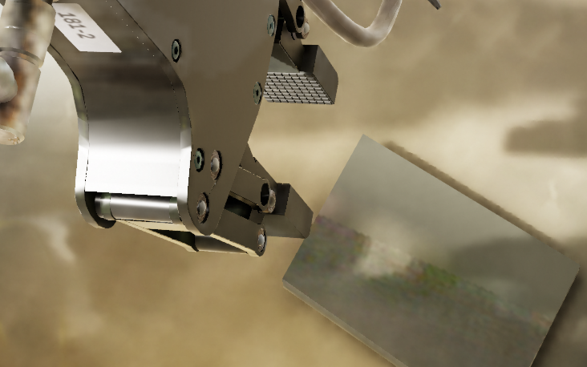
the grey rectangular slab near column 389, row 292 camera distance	0.462 meters
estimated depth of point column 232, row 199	0.385 meters
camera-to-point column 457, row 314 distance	0.459 meters
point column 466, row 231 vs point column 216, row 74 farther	Point column 466, row 231
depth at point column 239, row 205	0.383 meters
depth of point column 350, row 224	0.469 meters
